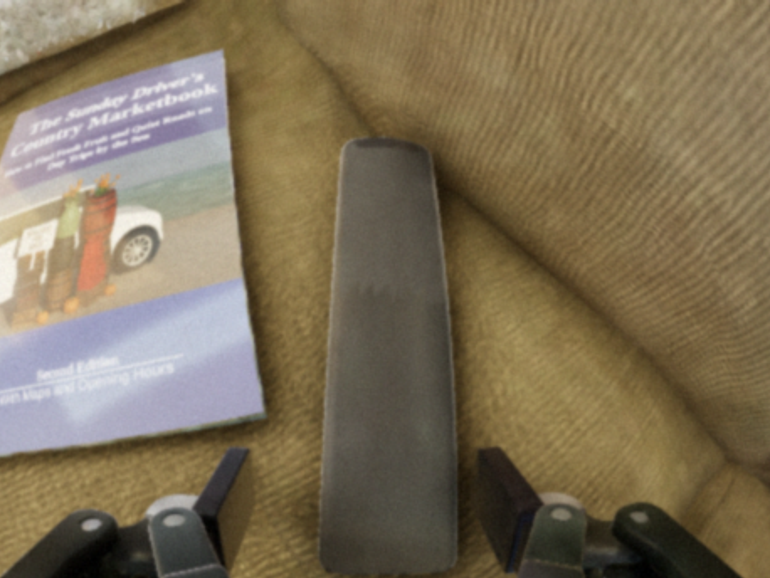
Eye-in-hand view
If we only count the gripper's forward direction, how far is the purple book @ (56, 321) from the fingertips? Tell me briefly.
Looks like 0.025 m.

How far is point (76, 388) from the fingertips, broken down into sideways, up-down and forward-back? Tell me briefly.
About 0.111 m left, 0.020 m up and 0.011 m forward.

How far forward of the tool tip is point (247, 350), along the tool axis? Tell me briefly.
0.021 m forward.

What planar move lines the claw up with the purple book, no forward motion? Tell me briefly.
0.129 m left and 0.044 m up, roughly.

how far do I still have to push forward to be even with point (416, 215)
Tell me briefly.
Approx. 0.049 m.

Need the left-right offset of point (247, 350) wrt the fingertips. Tell me briefly.
About 0.041 m left, I think.

To line the hand up with point (416, 215), how far left or right, and how far up or down? Answer in a sentence.
Jog 0.023 m right and 0.084 m up.

need the TCP aimed at point (247, 350), camera frame up or down? Tell me briefly.
Up in the wrist-cam view.

